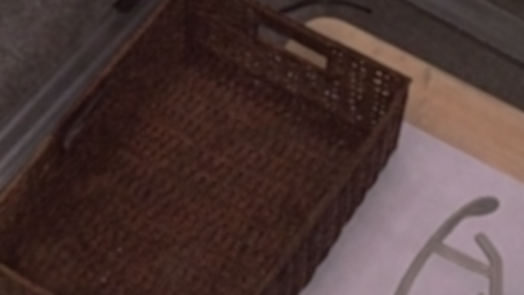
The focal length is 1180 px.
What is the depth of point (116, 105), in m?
1.205
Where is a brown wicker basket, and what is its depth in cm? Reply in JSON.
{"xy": [209, 188], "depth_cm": 120.5}
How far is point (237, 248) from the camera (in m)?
1.167
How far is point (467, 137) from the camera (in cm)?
125.3
